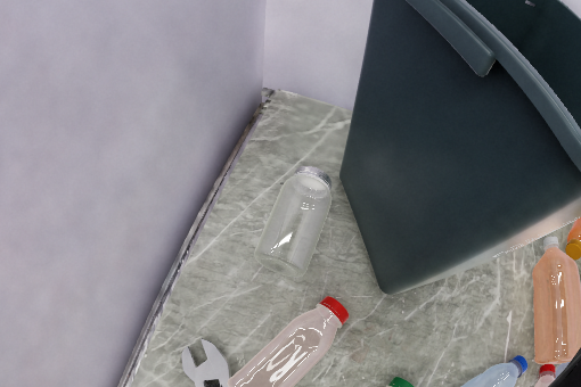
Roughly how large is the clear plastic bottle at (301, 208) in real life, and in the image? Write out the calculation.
Actual size ≈ 13.7 cm
Edges: (276, 272), (315, 174)
Size in the image = √((315 - 276)² + (272 - 174)²) = 105 px
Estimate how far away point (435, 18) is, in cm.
14.5
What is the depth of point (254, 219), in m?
0.452
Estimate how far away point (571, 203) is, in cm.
11.7
